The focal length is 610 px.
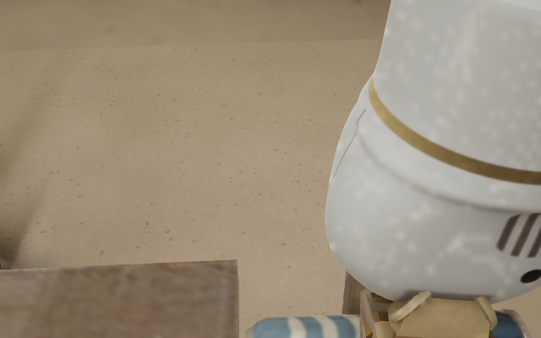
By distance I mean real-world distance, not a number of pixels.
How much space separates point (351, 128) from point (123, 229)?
1561 mm

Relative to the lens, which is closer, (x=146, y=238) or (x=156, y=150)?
(x=146, y=238)

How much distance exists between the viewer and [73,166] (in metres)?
1.969

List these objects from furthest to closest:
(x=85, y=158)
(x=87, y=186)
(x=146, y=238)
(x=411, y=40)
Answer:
(x=85, y=158)
(x=87, y=186)
(x=146, y=238)
(x=411, y=40)

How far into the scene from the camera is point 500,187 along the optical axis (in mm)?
176

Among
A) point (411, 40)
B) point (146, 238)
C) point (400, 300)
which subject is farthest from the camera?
point (146, 238)

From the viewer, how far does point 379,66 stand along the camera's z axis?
7.86 inches

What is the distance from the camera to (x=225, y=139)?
6.826 feet

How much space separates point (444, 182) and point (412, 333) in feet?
0.212

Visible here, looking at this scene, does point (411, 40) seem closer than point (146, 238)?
Yes

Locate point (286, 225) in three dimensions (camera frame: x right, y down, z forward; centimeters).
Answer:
(4.6, 15.7, 170.2)

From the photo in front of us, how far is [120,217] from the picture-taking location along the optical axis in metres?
1.749

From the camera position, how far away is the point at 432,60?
171 millimetres

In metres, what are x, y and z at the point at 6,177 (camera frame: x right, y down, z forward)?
(-0.836, 0.028, 1.928)

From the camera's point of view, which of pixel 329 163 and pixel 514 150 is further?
pixel 329 163

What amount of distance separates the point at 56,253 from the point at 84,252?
0.243 ft

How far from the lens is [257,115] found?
221.3 centimetres

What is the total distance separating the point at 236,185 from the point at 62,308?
1.476 m

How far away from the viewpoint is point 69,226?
172.4 cm

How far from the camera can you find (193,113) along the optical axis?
2236mm

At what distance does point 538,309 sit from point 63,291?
4.282ft

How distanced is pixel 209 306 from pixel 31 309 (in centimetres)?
11.3

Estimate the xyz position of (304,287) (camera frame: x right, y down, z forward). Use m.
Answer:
(0.085, 0.293, 1.504)
